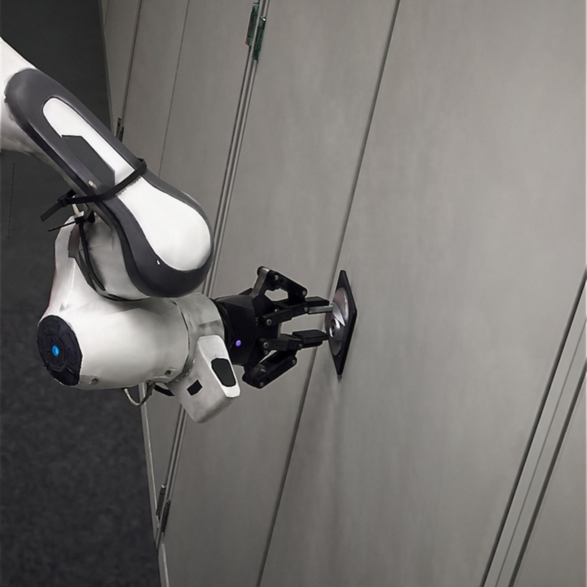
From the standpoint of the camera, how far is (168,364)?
1.75 meters

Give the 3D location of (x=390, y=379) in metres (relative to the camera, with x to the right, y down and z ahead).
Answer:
(0.095, 0.084, 1.743)

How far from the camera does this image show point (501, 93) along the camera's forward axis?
1.48 metres

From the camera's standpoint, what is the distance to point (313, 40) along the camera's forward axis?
2190mm

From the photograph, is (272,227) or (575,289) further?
(272,227)

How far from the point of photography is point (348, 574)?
1.83m

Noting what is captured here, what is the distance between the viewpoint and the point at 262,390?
7.615ft

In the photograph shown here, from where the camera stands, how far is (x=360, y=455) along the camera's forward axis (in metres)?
1.83

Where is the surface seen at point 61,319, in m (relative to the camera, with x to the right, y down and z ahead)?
(-0.221, 0.024, 1.691)

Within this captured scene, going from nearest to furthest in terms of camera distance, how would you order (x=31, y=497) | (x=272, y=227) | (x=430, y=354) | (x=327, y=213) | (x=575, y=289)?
(x=575, y=289), (x=430, y=354), (x=327, y=213), (x=272, y=227), (x=31, y=497)

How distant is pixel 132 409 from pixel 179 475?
19.59 inches

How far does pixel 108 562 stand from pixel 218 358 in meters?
1.33

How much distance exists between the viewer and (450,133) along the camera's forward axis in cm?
161.0

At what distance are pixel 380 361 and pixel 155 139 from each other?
5.918ft

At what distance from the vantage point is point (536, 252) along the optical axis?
4.477ft

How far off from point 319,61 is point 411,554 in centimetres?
74.5

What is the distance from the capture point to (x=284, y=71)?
2348mm

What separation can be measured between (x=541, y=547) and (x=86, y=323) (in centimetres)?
56.3

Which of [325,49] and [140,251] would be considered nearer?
[140,251]

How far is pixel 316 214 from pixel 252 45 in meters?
0.54

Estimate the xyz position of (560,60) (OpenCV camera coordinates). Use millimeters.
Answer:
(203, -177, 1349)

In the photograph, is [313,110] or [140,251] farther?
[313,110]

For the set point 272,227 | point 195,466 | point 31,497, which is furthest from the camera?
point 31,497
